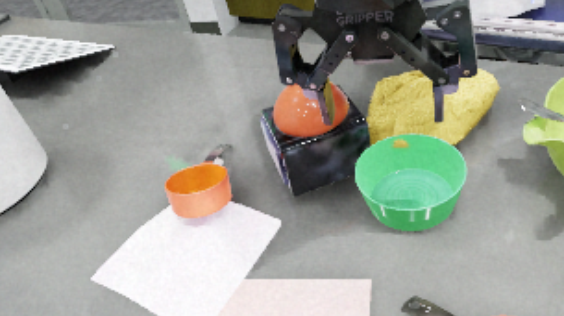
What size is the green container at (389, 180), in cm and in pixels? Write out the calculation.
Real size ~ 11.7 cm
Opposite edges: (357, 182), (464, 182)
Apparent size = 464 - 357 = 107 px
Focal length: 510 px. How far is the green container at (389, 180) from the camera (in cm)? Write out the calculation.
Distance from the camera = focal length * real size / apparent size = 510 * 11.7 / 107 = 55.8 cm
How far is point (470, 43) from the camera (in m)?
0.352
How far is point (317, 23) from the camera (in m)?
0.366
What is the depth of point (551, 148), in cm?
50.6
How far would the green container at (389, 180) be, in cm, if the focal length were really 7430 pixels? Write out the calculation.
Distance from the camera = focal length * real size / apparent size = 7430 * 11.7 / 107 = 812.4 cm
